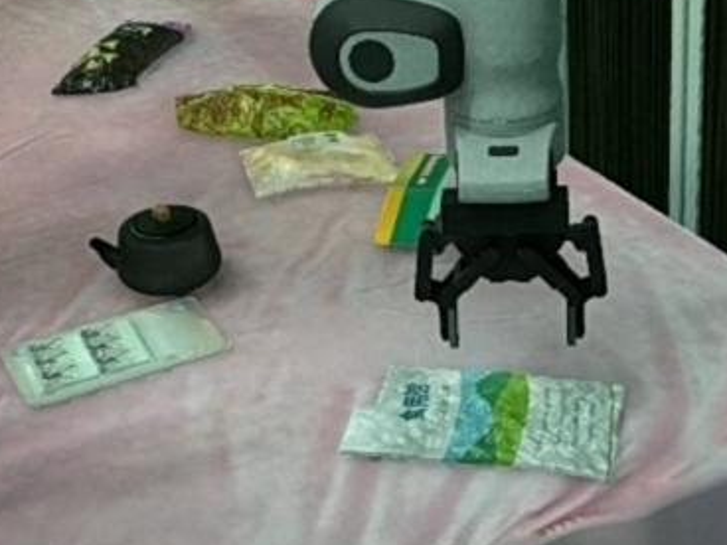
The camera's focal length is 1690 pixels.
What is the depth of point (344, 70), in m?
1.171
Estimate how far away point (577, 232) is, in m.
1.275
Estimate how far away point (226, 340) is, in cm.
147.3
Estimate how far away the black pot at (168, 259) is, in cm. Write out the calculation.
Physical size ≈ 9.6 cm
Edge pixels: (118, 274), (213, 227)
Size in pixels = √((213 − 118)² + (274 − 227)²) = 106 px
Depth = focal length × physical size ÷ size in pixels = 1690 × 9.6 ÷ 106 = 153.1 cm
